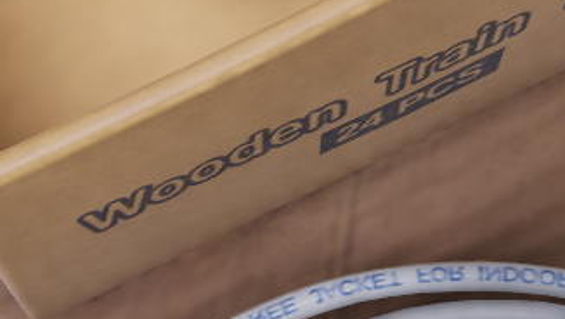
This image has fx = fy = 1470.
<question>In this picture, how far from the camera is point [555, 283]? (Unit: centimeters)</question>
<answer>24.2 cm</answer>
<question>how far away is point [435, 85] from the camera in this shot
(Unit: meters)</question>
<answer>0.231 m</answer>
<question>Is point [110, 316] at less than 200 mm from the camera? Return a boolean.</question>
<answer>false</answer>
